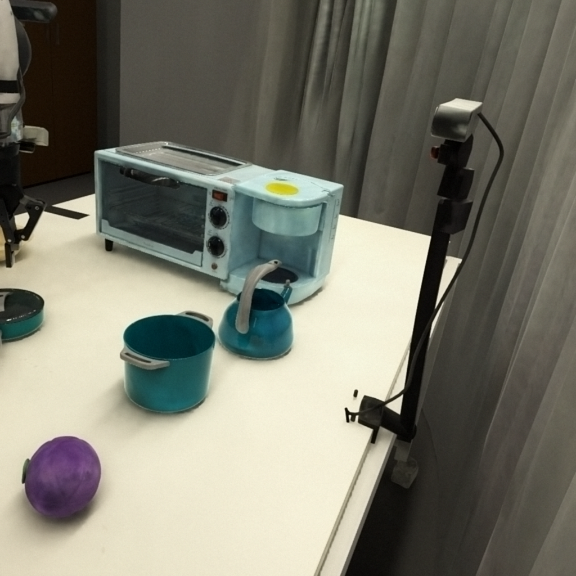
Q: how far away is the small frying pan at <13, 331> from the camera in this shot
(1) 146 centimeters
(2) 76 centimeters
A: 2
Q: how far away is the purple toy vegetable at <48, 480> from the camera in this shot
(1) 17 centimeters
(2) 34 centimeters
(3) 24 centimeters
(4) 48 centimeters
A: 4
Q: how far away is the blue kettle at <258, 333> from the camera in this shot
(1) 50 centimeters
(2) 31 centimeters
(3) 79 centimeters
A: 3
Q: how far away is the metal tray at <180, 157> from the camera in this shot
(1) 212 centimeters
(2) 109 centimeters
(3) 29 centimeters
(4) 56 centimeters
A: 2
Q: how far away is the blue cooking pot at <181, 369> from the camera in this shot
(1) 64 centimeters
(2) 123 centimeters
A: 1
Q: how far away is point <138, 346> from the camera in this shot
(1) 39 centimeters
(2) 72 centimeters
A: 2
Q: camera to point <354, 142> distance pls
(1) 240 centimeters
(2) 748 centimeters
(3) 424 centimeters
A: 1
